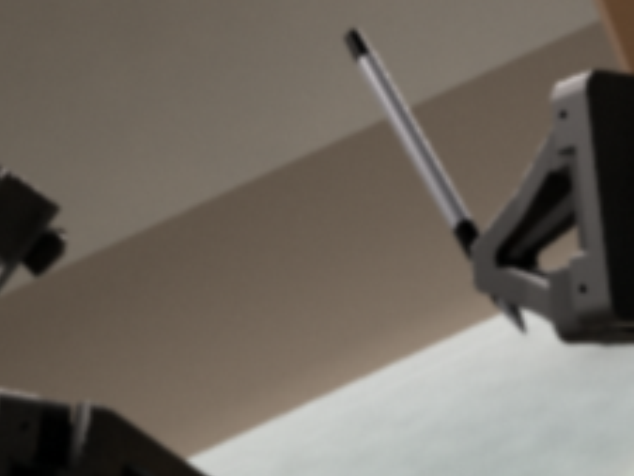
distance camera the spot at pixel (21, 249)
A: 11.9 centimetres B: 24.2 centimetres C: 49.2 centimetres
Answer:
C
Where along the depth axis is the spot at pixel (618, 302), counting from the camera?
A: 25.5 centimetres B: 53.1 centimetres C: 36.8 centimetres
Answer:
C
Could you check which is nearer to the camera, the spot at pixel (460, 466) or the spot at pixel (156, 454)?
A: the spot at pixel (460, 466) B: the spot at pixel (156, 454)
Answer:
B
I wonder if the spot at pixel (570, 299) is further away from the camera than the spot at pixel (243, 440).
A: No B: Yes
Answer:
A
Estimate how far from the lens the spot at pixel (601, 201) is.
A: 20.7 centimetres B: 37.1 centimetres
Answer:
B
